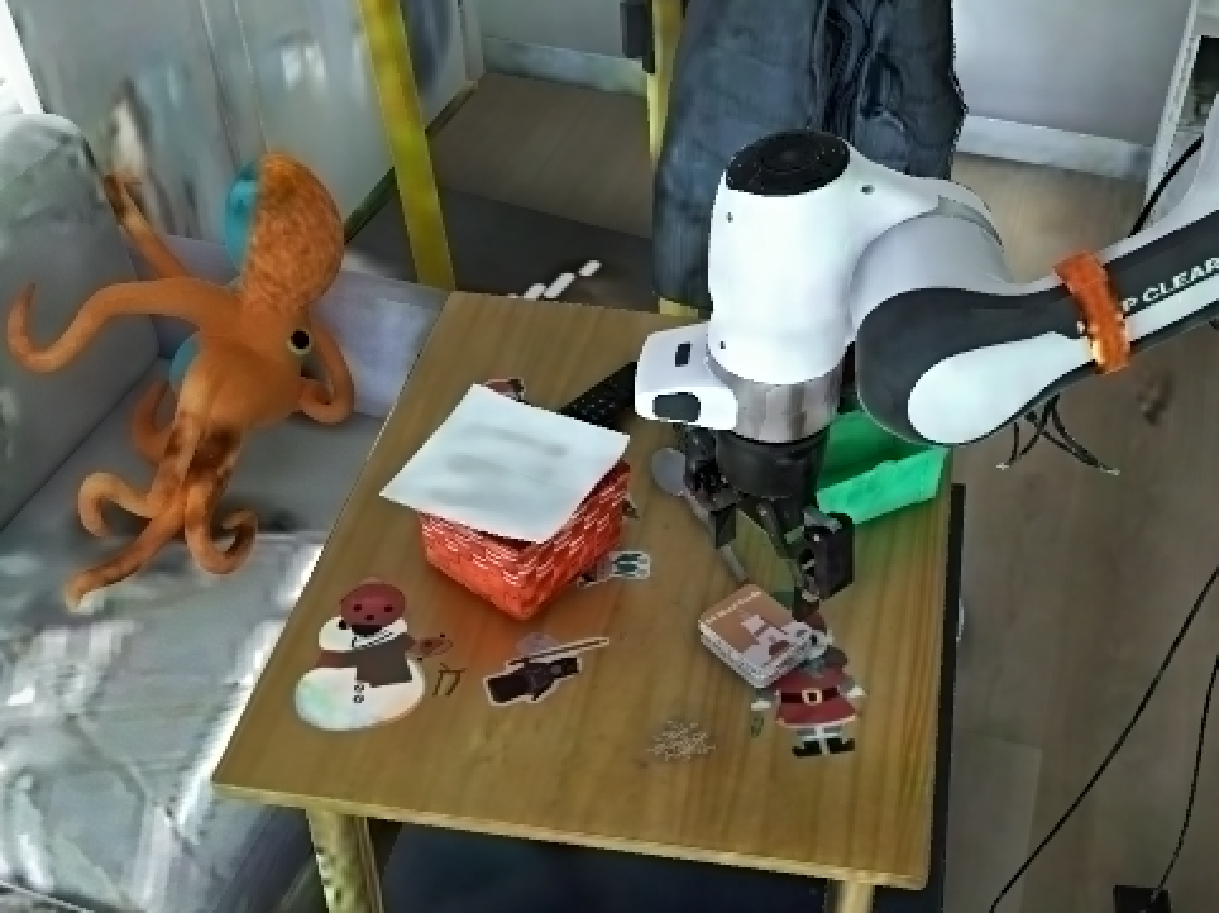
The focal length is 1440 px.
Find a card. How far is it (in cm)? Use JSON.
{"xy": [752, 628], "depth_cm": 109.5}
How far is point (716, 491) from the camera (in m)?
1.014
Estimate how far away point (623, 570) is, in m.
1.167
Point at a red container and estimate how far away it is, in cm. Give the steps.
Location: (532, 570)
Endpoints: (445, 572), (621, 527)
Size in pixels = √((621 - 445)² + (572 - 527)²) = 182 px
Real size ≈ 14.4 cm
Depth = focal length × real size / size in pixels = 1440 × 14.4 / 182 = 113.9 cm
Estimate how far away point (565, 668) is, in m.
1.092
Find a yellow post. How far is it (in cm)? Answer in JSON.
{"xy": [403, 158], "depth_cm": 246.2}
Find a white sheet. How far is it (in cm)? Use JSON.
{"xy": [507, 448], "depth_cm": 112.8}
